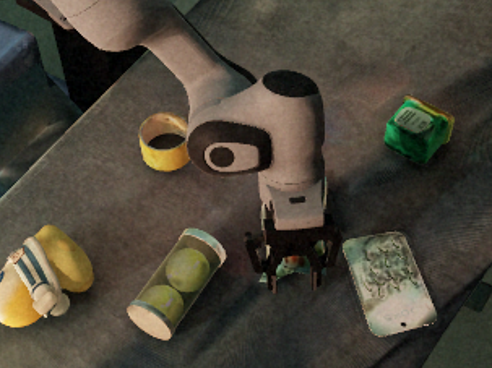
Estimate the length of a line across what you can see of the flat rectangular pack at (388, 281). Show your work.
Actual size ≈ 9.7 cm
Edges: (357, 292), (418, 271)
Size in the image = √((418 − 357)² + (292 − 271)²) = 65 px
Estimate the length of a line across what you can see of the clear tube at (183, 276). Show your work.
Actual size ≈ 7.0 cm
Edges: (163, 261), (202, 289)
Size in the image = √((202 − 163)² + (289 − 261)²) = 48 px
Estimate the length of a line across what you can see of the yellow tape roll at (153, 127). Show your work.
Actual size ≈ 9.9 cm
Edges: (163, 112), (165, 170)
Size in the image = √((165 − 163)² + (170 − 112)²) = 58 px
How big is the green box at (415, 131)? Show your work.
Actual size ≈ 8.9 cm
Edges: (391, 118), (439, 145)
Size in the image = √((439 − 391)² + (145 − 118)²) = 55 px
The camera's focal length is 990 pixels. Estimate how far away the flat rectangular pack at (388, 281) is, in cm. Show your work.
Distance = focal length × actual size / size in the image = 990 × 9.7 / 65 = 147.7 cm
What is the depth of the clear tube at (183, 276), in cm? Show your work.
Distance = focal length × actual size / size in the image = 990 × 7.0 / 48 = 144.4 cm
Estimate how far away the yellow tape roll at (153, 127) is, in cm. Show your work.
Distance = focal length × actual size / size in the image = 990 × 9.9 / 58 = 169.0 cm
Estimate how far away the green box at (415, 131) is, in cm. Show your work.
Distance = focal length × actual size / size in the image = 990 × 8.9 / 55 = 160.2 cm
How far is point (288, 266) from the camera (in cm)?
148.7
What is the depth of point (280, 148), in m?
1.264
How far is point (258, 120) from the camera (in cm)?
125.0
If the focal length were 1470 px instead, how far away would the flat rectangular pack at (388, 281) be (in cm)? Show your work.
Distance = focal length × actual size / size in the image = 1470 × 9.7 / 65 = 219.4 cm
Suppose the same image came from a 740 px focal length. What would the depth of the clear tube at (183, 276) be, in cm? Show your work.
Distance = focal length × actual size / size in the image = 740 × 7.0 / 48 = 107.9 cm
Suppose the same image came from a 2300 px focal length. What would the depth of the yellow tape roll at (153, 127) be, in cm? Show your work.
Distance = focal length × actual size / size in the image = 2300 × 9.9 / 58 = 392.6 cm
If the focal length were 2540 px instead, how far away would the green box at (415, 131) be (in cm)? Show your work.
Distance = focal length × actual size / size in the image = 2540 × 8.9 / 55 = 411.0 cm
